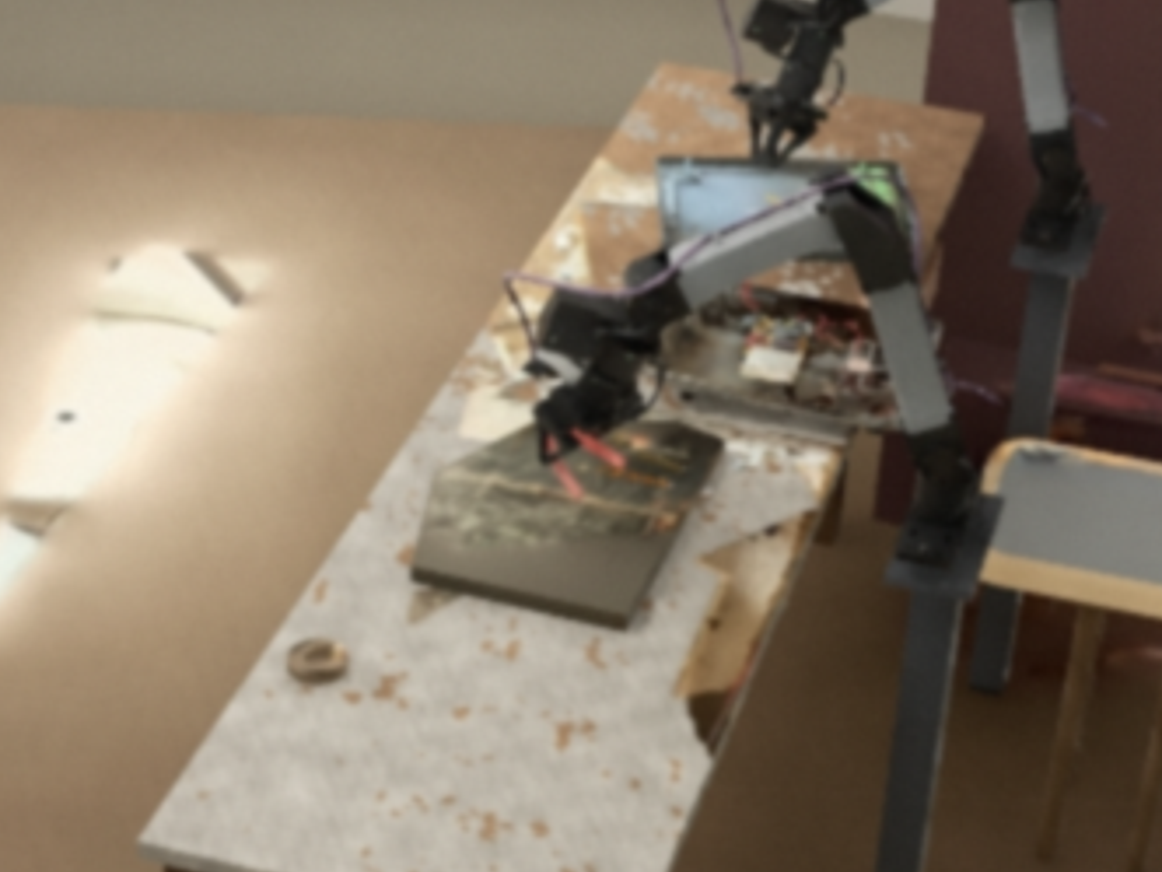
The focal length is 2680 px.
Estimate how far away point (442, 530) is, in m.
3.110
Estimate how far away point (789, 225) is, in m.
2.875
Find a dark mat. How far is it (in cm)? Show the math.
Location: (477, 530)
Edges: (434, 475), (678, 533)
Size in pixels = √((678 − 434)² + (533 − 475)²) = 251 px
Physical size ≈ 30.7 cm
Depth = focal length × physical size ÷ size in pixels = 2680 × 30.7 ÷ 251 = 327.8 cm
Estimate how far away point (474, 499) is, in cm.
316.7
